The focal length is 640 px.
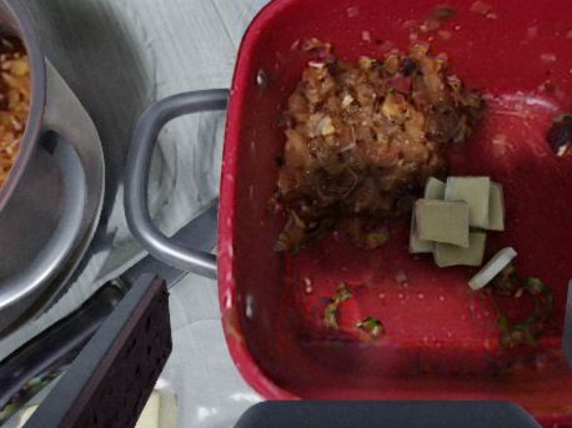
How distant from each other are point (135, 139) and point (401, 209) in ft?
0.55

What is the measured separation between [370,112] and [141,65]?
178 millimetres

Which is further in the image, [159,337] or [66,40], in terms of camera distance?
[66,40]

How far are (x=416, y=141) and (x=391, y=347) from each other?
130 mm

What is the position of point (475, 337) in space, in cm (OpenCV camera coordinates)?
(11.4, 7.4, 38.0)

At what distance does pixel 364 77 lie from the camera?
40.7cm

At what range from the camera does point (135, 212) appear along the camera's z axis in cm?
32.9

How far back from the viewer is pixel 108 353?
0.13 meters

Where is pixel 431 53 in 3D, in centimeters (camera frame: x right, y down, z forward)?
(9.5, -10.6, 40.9)

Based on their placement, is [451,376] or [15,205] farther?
[451,376]

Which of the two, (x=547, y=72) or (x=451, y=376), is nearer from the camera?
(x=451, y=376)

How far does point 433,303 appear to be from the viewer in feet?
1.28

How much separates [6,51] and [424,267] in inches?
11.43

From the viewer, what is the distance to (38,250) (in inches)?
14.40

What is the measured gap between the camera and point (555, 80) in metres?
0.41

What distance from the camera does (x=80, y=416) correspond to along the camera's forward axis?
0.11 metres

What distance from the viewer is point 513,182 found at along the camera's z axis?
0.41m
